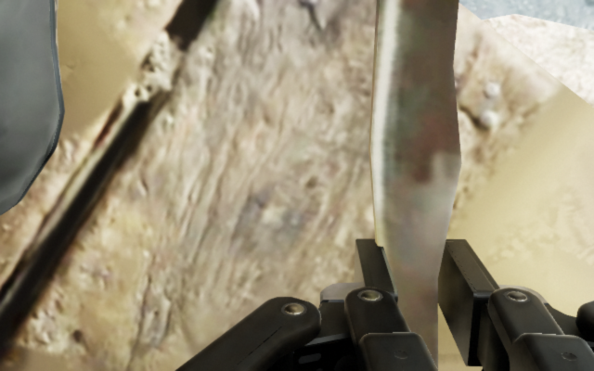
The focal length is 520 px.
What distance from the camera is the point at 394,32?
14.3 cm

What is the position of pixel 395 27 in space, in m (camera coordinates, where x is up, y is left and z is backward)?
(0.043, -0.027, -0.143)

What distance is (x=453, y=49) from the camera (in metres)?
0.14

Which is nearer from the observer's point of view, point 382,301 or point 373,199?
point 382,301

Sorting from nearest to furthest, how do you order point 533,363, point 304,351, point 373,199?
1. point 533,363
2. point 304,351
3. point 373,199

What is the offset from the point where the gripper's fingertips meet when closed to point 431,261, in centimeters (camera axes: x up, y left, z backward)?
(0.3, -0.5, 0.9)

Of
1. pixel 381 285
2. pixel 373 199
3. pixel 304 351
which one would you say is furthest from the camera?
pixel 373 199

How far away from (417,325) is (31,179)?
0.12m

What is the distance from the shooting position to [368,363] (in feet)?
0.31

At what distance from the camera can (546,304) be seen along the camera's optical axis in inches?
5.30

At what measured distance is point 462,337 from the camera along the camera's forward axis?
0.14 meters

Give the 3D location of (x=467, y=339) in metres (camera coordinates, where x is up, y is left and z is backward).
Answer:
(-0.041, -0.045, -0.138)

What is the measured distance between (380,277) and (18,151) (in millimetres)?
111

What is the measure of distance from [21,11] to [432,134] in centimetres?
12.9

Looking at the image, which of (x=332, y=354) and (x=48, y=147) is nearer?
(x=332, y=354)

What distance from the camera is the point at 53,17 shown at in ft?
0.46

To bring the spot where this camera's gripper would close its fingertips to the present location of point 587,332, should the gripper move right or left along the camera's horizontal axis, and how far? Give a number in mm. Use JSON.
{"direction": "right", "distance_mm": 28}

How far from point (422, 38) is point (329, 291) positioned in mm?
73

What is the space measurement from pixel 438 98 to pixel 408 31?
20 mm

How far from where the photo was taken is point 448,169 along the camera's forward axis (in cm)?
15.4

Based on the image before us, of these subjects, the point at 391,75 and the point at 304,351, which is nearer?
the point at 304,351

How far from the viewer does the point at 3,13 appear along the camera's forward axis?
0.17m

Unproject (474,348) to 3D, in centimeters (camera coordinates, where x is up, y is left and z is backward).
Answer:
(-4.2, -4.6, -13.6)

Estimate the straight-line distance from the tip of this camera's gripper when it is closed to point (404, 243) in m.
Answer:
0.01

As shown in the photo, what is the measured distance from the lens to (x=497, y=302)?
12.2cm

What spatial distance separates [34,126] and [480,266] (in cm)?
13.4
